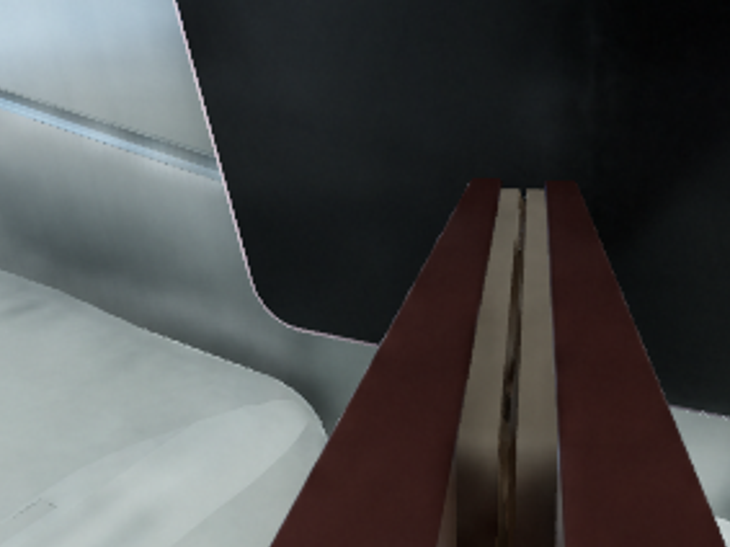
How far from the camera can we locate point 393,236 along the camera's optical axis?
89 millimetres

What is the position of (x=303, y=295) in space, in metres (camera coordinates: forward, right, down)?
(0.107, -0.009, 0.003)

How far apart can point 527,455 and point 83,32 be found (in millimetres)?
125

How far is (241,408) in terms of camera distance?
13.9 centimetres

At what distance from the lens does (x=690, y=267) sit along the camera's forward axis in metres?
0.06

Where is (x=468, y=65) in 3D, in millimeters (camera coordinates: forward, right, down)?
(67, 13, -26)

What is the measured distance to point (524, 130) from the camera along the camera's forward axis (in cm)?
6.7

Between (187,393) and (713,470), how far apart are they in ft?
0.35

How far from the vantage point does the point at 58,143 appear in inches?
5.77

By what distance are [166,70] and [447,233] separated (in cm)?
8.7

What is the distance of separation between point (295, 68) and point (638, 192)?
50 mm

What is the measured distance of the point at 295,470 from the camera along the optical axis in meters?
0.14

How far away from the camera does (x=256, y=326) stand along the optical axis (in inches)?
5.72

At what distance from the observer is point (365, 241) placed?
92mm

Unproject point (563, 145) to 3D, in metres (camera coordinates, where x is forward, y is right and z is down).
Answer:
(0.065, 0.025, -0.016)

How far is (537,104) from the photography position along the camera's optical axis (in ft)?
0.21
